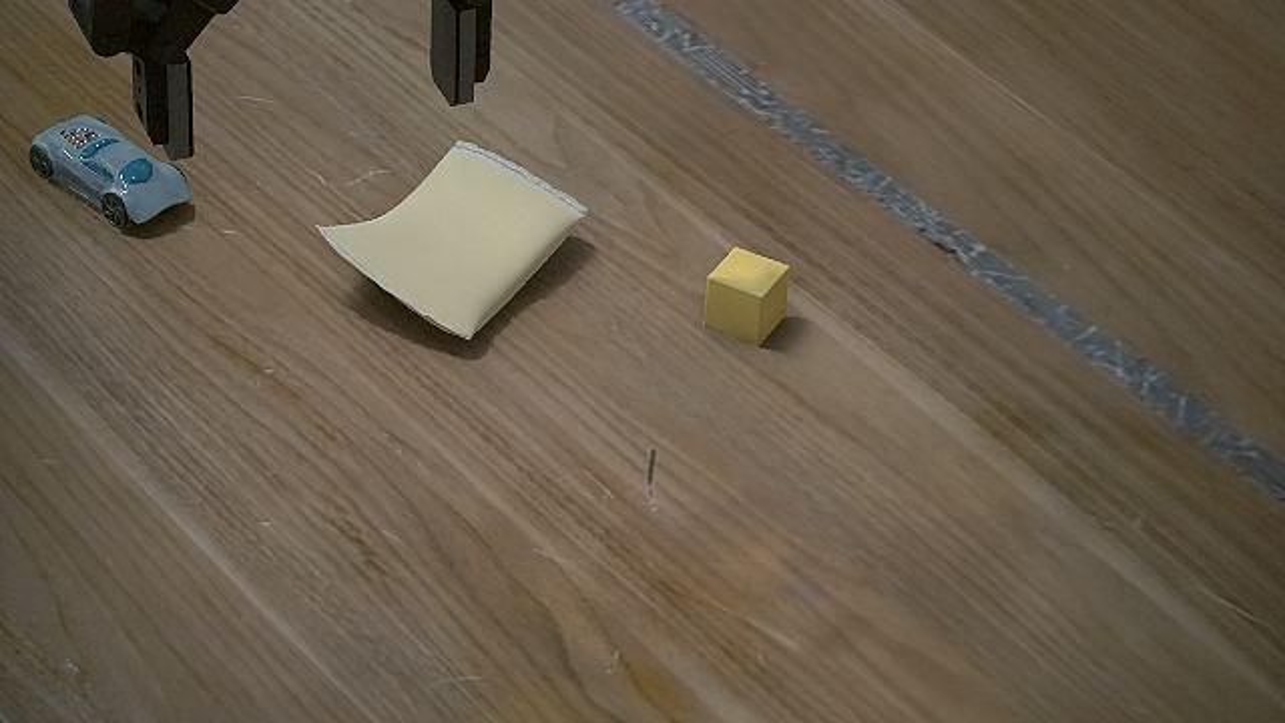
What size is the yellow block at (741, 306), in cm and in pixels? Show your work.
Real size ≈ 3.5 cm
Endpoints: (731, 337), (760, 255)
Apparent size = √((760 - 731)² + (337 - 255)²) = 87 px
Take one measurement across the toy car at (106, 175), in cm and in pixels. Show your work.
Real size ≈ 3.0 cm
Endpoints: (90, 202), (129, 140)
Apparent size = √((129 - 90)² + (202 - 140)²) = 73 px
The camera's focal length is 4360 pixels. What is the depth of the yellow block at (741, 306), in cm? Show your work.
Depth = focal length × real size / apparent size = 4360 × 3.5 / 87 = 175.4 cm
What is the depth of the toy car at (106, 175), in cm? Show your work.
Depth = focal length × real size / apparent size = 4360 × 3.0 / 73 = 179.2 cm
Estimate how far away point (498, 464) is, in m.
1.659
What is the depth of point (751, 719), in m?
1.552
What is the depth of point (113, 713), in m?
1.534
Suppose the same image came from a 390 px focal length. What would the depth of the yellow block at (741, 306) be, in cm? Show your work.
Depth = focal length × real size / apparent size = 390 × 3.5 / 87 = 15.7 cm
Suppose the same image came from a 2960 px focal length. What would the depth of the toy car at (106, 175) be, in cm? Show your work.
Depth = focal length × real size / apparent size = 2960 × 3.0 / 73 = 121.6 cm
